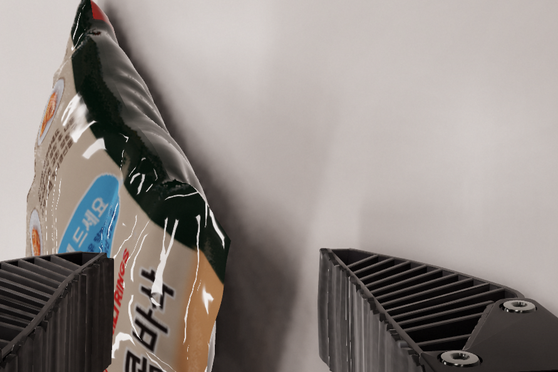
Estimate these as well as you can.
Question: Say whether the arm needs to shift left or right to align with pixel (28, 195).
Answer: left

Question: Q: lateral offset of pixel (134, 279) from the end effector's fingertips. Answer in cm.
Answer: left by 2.1 cm

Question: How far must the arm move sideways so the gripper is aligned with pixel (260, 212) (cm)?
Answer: right by 1.2 cm

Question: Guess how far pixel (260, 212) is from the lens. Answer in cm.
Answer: 22.4 cm

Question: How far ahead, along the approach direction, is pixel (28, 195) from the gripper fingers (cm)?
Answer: 10.6 cm

